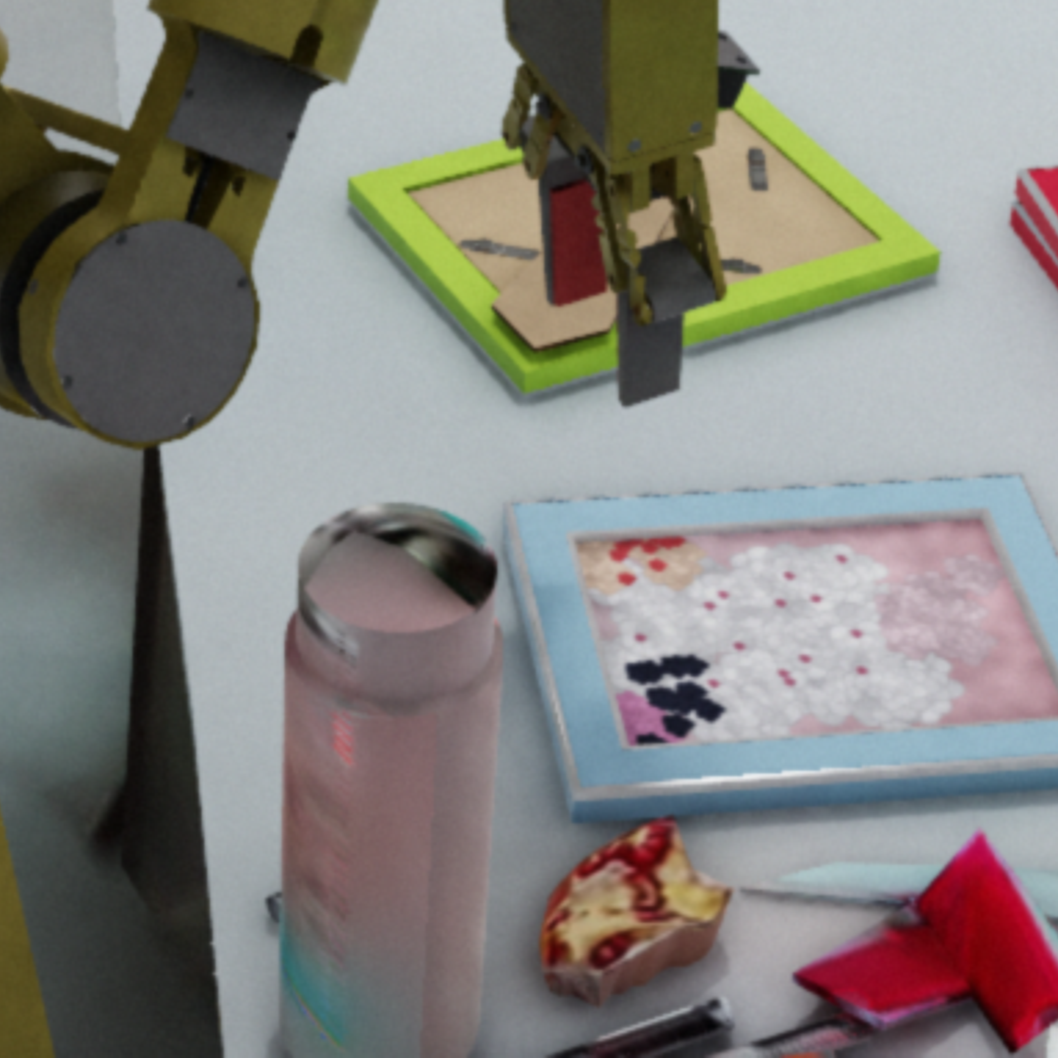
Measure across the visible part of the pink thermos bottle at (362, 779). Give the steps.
Actual span ≈ 6.6 cm
Endpoints: (282, 778), (494, 783)
Apparent span = √((494 − 282)² + (783 − 778)²) = 212 px
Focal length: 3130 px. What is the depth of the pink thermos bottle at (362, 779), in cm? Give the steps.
Depth = focal length × actual span ÷ apparent span = 3130 × 6.6 ÷ 212 = 97.4 cm
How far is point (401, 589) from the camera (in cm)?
92.5
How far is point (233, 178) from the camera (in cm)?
96.2
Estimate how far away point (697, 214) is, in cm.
108.9
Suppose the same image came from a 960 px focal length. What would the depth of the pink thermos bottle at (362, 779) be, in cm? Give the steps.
Depth = focal length × actual span ÷ apparent span = 960 × 6.6 ÷ 212 = 29.9 cm
